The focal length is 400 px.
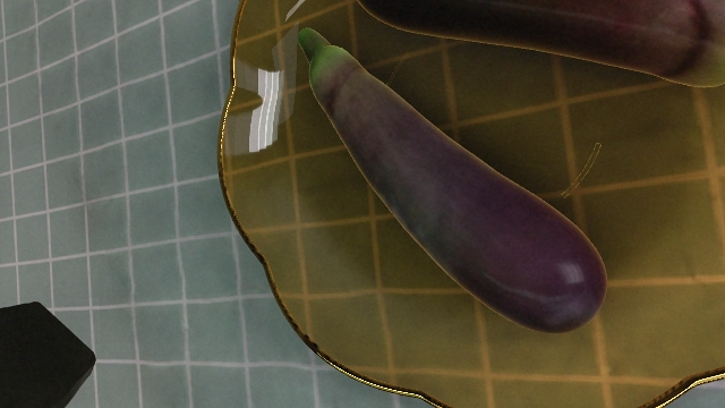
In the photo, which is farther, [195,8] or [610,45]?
[195,8]

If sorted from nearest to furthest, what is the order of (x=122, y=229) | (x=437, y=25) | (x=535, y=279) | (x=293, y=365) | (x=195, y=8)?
1. (x=535, y=279)
2. (x=437, y=25)
3. (x=293, y=365)
4. (x=195, y=8)
5. (x=122, y=229)

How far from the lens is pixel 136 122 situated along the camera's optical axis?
28.3 cm

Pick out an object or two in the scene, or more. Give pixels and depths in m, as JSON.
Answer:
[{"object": "purple eggplant", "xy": [434, 204], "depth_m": 0.146}]

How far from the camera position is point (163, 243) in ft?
0.887

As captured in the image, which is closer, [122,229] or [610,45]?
[610,45]

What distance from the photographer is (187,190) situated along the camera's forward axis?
26.3cm

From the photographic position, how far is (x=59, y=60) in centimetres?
32.1

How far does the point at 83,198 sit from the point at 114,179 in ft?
0.127

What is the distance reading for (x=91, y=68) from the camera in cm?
30.5

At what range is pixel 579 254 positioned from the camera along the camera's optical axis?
129 millimetres

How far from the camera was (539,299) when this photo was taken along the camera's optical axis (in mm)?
127

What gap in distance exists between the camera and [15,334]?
0.078 meters

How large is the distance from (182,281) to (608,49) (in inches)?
10.31

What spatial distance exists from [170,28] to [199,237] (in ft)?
0.472

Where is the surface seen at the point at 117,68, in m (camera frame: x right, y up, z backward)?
(-0.180, 0.099, -0.293)

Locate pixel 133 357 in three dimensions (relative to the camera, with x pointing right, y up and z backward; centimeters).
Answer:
(-16.2, -10.8, -28.1)

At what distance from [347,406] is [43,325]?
165mm
